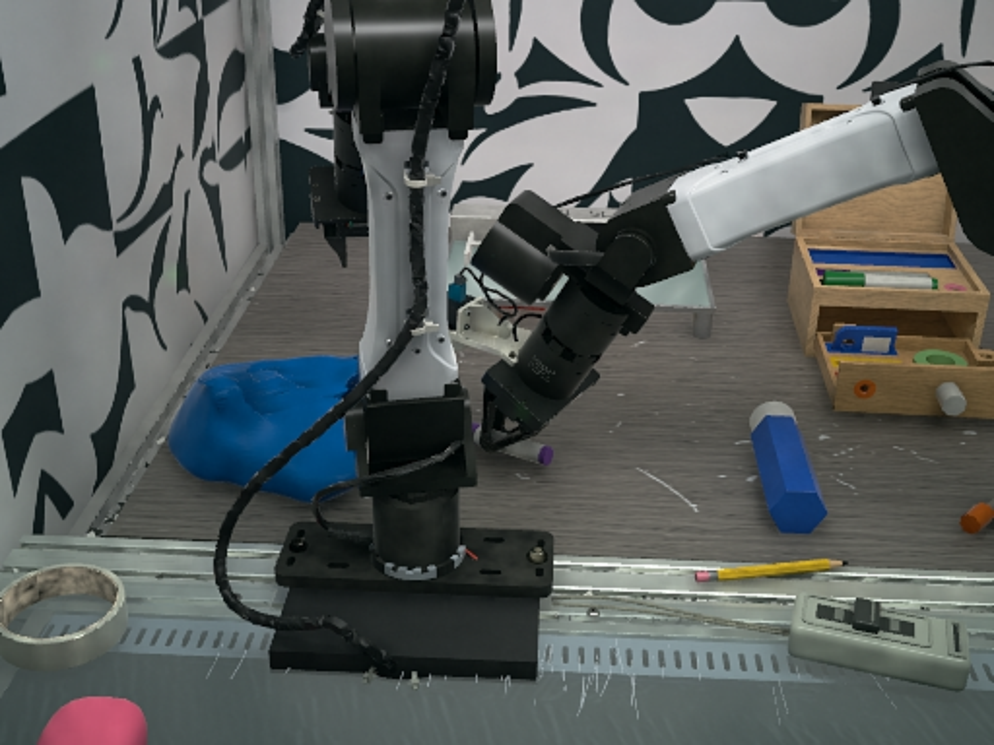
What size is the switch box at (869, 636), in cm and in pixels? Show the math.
Real size ≈ 11.2 cm
Endpoints: (792, 620), (970, 657)
Apparent size = sqrt((970 - 792)^2 + (657 - 620)^2) = 182 px
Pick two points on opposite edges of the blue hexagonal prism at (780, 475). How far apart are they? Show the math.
Real size ≈ 4.3 cm
Endpoints: (761, 482), (813, 466)
Apparent size = sqrt((813 - 761)^2 + (482 - 466)^2) = 54 px
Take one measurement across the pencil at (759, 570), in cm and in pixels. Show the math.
Real size ≈ 12.1 cm
Endpoints: (695, 577), (848, 562)
Apparent size = sqrt((848 - 695)^2 + (577 - 562)^2) = 154 px
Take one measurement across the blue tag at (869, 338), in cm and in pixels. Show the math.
Real size ≈ 5.8 cm
Endpoints: (835, 337), (894, 340)
Apparent size = sqrt((894 - 835)^2 + (340 - 337)^2) = 59 px
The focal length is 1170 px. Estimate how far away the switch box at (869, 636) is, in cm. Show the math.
Distance from the camera = focal length * real size / apparent size = 1170 * 11.2 / 182 = 72.0 cm
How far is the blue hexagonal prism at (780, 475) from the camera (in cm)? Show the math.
Distance from the camera = focal length * real size / apparent size = 1170 * 4.3 / 54 = 93.2 cm
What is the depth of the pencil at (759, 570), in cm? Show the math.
Distance from the camera = focal length * real size / apparent size = 1170 * 12.1 / 154 = 91.9 cm
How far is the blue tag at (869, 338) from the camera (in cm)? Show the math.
Distance from the camera = focal length * real size / apparent size = 1170 * 5.8 / 59 = 115.0 cm
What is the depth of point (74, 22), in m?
0.98
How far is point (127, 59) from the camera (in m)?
1.10
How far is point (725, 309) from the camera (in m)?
1.31
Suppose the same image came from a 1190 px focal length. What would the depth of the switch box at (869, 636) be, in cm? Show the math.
Distance from the camera = focal length * real size / apparent size = 1190 * 11.2 / 182 = 73.2 cm
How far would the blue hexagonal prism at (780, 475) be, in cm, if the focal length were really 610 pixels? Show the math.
Distance from the camera = focal length * real size / apparent size = 610 * 4.3 / 54 = 48.6 cm
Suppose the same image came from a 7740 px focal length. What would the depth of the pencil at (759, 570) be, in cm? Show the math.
Distance from the camera = focal length * real size / apparent size = 7740 * 12.1 / 154 = 608.1 cm
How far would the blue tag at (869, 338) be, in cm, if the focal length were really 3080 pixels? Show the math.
Distance from the camera = focal length * real size / apparent size = 3080 * 5.8 / 59 = 302.8 cm
